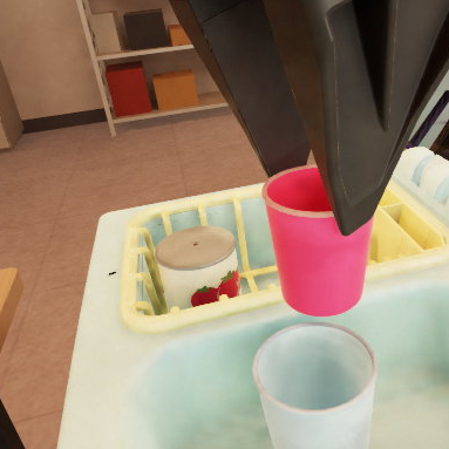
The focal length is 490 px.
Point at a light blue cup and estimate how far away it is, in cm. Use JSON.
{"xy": [303, 389], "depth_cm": 22.9}
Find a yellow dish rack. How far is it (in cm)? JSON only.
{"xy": [143, 322], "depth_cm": 23.4}
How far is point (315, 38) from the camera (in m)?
0.107
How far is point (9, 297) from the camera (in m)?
0.472
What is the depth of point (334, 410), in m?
0.174
